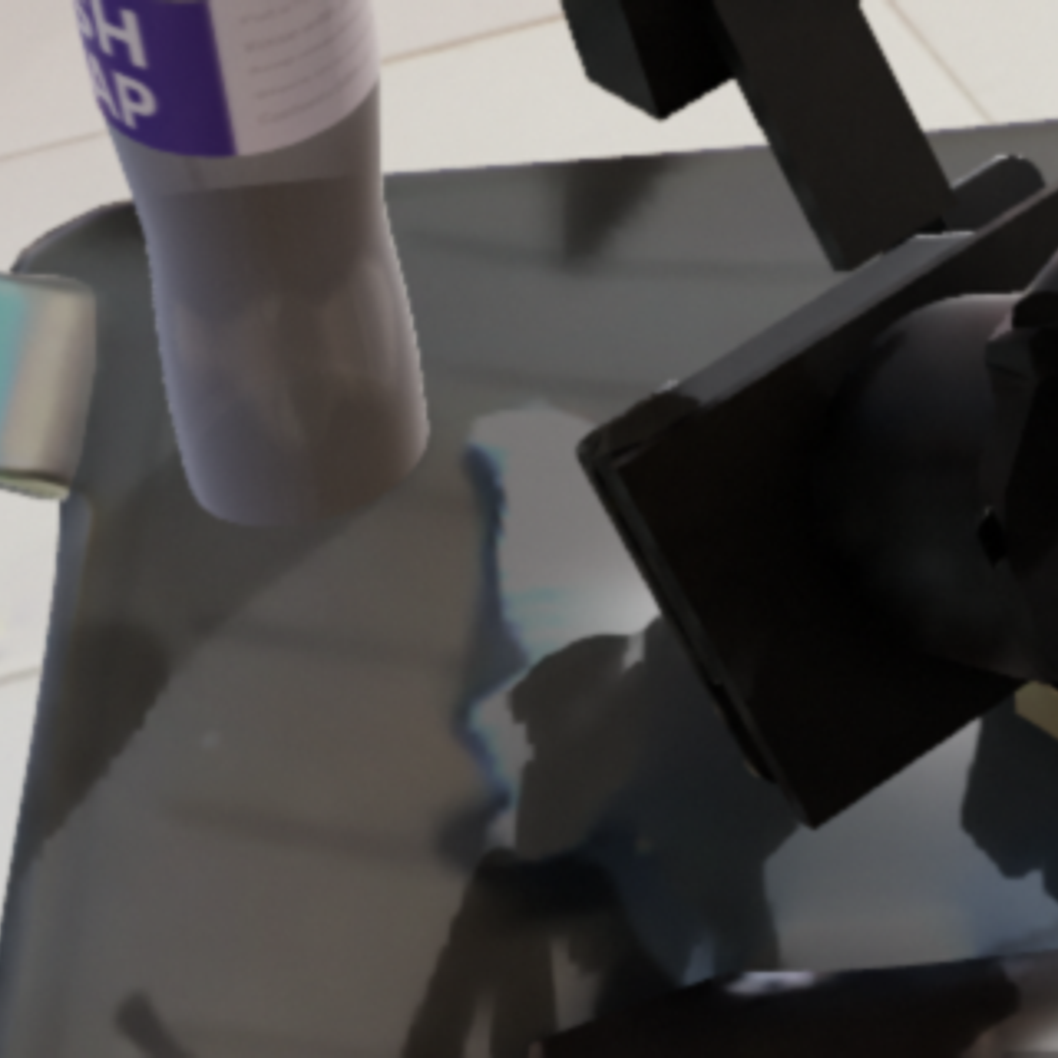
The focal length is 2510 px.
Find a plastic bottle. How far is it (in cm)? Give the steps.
Pixel: (259, 305)
Edges: (148, 267), (389, 237)
Span in the image = √((389 − 148)² + (267 − 237)²) = 243 px
Actual span ≈ 5.0 cm
Distance from the camera = focal length × actual span ÷ span in the image = 2510 × 5.0 ÷ 243 = 51.6 cm
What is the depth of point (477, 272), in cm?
61.4
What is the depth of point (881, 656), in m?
0.39
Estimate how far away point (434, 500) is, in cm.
54.9
